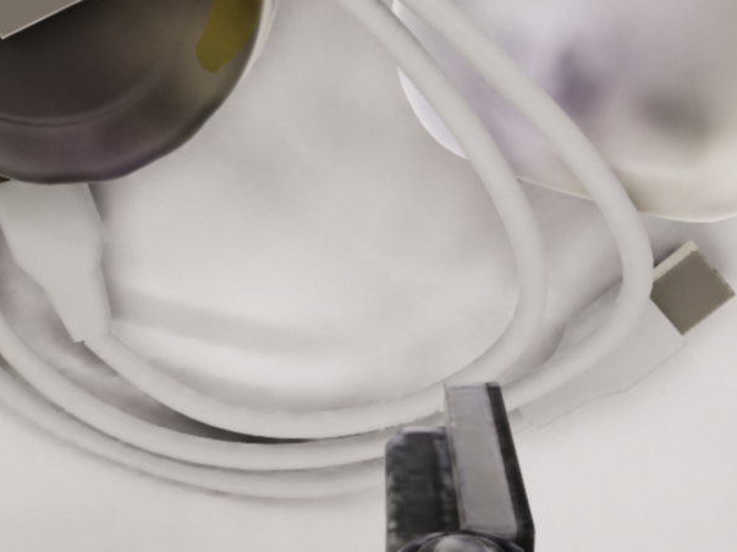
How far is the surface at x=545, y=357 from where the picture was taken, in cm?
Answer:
Approximately 25.8 centimetres
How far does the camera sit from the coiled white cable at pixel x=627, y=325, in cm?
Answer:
Approximately 22.0 centimetres
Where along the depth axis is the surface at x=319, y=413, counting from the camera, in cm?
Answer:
Approximately 24.8 centimetres
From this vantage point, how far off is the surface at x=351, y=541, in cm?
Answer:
Approximately 27.0 centimetres
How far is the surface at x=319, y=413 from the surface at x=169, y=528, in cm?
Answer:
Approximately 4.3 centimetres
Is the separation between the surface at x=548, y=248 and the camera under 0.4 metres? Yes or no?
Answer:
Yes
